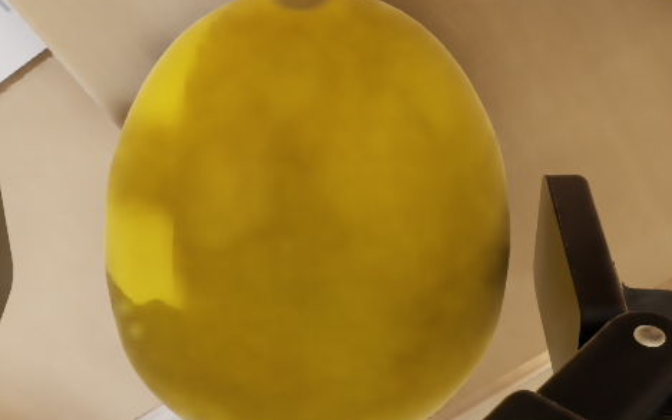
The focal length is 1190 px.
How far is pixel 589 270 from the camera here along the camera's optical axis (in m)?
0.164

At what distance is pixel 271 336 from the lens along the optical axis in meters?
0.166

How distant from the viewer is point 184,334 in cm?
17.1

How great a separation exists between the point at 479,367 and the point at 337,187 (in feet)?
0.376

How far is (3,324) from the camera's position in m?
0.274

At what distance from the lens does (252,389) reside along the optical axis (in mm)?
172

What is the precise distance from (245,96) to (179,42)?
0.74 inches

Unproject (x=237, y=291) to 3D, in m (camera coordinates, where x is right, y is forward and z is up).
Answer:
(-0.014, 0.164, -0.011)

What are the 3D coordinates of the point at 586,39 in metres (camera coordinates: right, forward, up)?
(0.047, 0.219, 0.032)

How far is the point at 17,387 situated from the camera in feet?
0.937

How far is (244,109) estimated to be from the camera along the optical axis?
16.0 cm

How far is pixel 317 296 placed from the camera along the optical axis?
163 mm

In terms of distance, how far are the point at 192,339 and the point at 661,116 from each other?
0.367ft

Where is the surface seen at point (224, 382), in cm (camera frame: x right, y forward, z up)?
(-1.6, 17.3, -2.5)

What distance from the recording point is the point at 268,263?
0.530 feet
